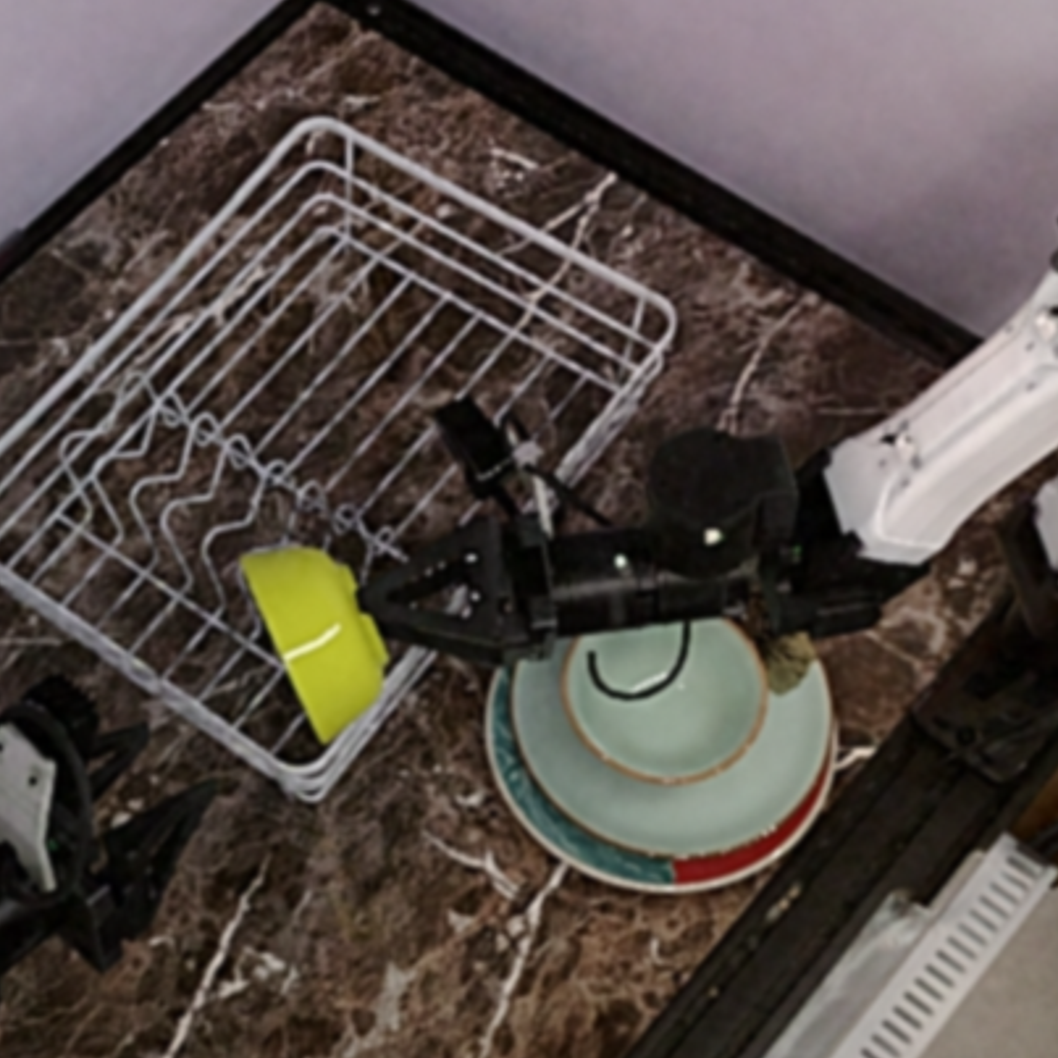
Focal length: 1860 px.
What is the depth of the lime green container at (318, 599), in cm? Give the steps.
Real size ≈ 10.0 cm
Opposite edges: (286, 549), (362, 716)
Size in pixels = √((362 − 286)² + (716 − 549)²) = 183 px
Depth = focal length × real size / size in pixels = 1860 × 10.0 / 183 = 101.6 cm
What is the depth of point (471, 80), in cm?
149.7
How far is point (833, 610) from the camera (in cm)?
97.0
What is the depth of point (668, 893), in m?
1.135
